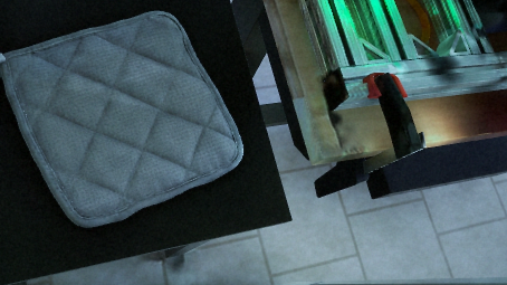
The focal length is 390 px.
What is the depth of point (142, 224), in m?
0.405
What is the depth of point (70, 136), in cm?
40.4
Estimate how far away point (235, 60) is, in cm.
47.9
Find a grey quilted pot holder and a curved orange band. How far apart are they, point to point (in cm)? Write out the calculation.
Grey quilted pot holder: pixel (101, 122), depth ≈ 41.7 cm
Curved orange band: pixel (420, 15), depth ≈ 57.4 cm
Gap across the image ≈ 46.6 cm
Depth gap = 57.4 - 41.7 = 15.7 cm
Distance = √(gap across the image² + depth gap²) = √(46.6² + 15.7²) = 49.2 cm
